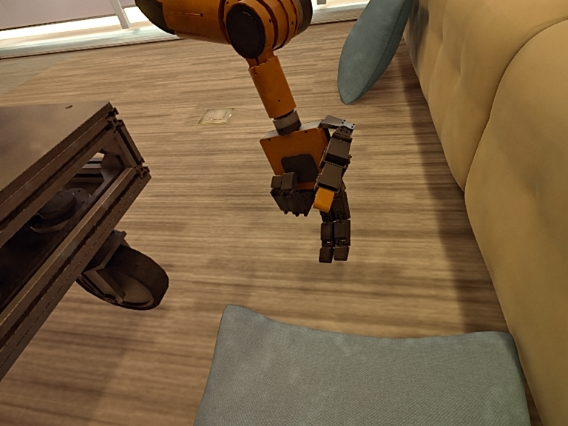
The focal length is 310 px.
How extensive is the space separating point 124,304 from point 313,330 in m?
0.398

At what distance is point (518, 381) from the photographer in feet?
1.220

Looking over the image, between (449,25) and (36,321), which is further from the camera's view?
(449,25)

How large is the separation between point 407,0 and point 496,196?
75.5 cm

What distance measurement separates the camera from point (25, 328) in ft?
1.067

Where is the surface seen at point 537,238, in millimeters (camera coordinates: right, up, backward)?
(307, -31, -377)

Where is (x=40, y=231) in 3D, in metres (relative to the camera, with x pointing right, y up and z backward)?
(-0.344, -0.026, -0.439)

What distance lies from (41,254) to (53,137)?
0.139 m

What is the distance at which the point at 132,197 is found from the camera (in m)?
0.478

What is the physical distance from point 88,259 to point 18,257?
100mm

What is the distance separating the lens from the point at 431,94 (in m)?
0.874

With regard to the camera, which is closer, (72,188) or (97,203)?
(97,203)

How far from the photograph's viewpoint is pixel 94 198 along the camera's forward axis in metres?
0.432

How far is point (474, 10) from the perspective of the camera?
60.9 cm

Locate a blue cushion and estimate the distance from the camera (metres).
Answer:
(376, 41), 1.040 metres

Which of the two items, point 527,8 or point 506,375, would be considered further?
point 527,8

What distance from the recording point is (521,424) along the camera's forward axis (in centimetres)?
33.4

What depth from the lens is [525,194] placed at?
41.7 centimetres
